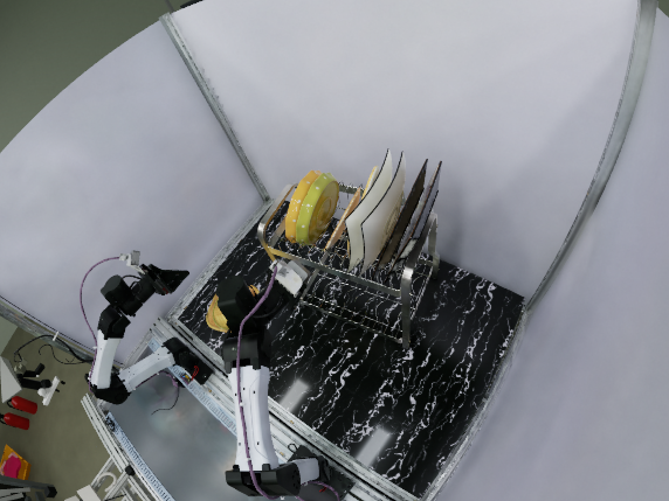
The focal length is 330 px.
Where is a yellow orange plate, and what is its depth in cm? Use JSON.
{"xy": [296, 208], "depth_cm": 73.9}
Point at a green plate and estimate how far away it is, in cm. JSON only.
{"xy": [326, 190], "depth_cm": 75.5}
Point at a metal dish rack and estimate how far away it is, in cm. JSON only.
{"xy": [284, 194], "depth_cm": 85.2}
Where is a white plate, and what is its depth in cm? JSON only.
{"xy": [376, 225], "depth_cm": 57.7}
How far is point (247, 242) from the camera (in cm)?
139.8
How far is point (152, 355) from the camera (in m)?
1.003
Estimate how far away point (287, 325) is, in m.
1.127
